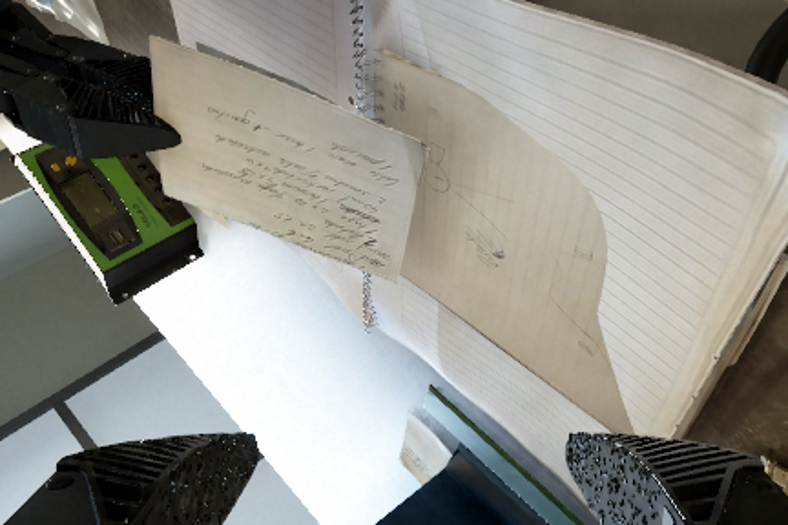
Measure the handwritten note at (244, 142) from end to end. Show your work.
Real size ≈ 14.7 cm
Edge pixels: (153, 107), (413, 208)
Apparent size = sqrt((413 - 153)^2 + (208 - 107)^2) = 279 px
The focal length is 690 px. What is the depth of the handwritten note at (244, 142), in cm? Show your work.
Distance = focal length * real size / apparent size = 690 * 14.7 / 279 = 36.4 cm
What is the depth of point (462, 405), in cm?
50.8
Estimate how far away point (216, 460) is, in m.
0.16
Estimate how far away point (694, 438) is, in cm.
34.8
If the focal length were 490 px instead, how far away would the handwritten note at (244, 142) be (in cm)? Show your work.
Distance = focal length * real size / apparent size = 490 * 14.7 / 279 = 25.8 cm
